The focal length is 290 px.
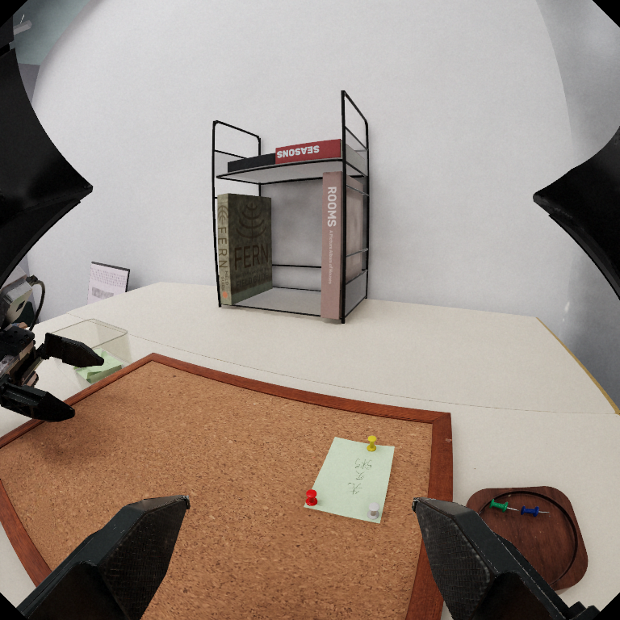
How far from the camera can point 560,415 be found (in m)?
0.226

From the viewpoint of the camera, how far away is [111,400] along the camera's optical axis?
263 millimetres

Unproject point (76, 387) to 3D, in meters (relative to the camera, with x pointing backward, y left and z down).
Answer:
(-0.299, 0.324, 0.107)

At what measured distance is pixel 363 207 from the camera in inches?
25.80

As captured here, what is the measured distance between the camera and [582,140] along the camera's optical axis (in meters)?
0.367

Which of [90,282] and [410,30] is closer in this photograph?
[410,30]

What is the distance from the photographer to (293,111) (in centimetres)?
64.2

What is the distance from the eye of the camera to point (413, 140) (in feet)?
1.840

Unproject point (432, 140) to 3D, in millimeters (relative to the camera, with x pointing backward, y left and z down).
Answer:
(-544, -281, -391)

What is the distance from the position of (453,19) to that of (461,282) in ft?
2.327

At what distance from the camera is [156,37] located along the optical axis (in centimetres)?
71.0

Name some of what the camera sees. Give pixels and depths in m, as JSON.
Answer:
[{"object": "black framed shelf", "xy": [358, 165], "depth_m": 0.540}, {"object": "green note", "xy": [349, 482], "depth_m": 0.179}, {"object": "red book", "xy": [334, 148], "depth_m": 0.457}, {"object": "dark green book", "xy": [249, 242], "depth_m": 0.666}]

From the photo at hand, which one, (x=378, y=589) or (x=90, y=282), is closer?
(x=378, y=589)

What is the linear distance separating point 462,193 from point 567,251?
303 millimetres

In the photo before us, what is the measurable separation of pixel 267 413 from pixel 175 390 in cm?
11.8

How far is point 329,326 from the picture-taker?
0.527 meters

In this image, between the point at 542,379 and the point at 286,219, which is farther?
the point at 286,219

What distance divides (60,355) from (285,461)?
26.9 cm
